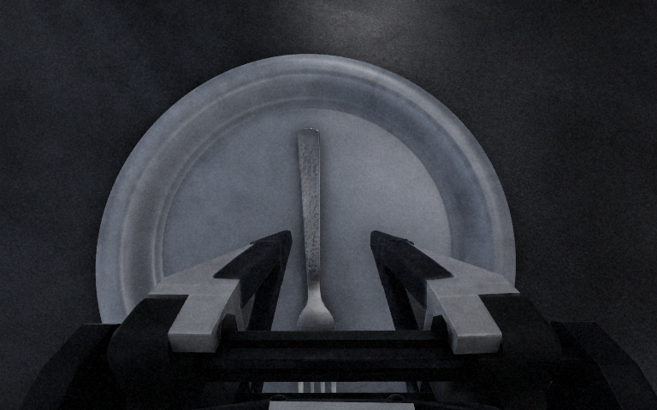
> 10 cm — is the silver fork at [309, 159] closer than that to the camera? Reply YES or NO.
NO.
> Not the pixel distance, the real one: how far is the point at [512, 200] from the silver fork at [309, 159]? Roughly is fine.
15 cm.
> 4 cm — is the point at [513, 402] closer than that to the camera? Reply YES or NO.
NO.
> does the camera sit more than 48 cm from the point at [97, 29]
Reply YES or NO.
NO.
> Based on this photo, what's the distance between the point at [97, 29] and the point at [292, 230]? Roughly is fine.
23 cm.
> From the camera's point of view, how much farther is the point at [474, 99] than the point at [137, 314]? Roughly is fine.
14 cm.
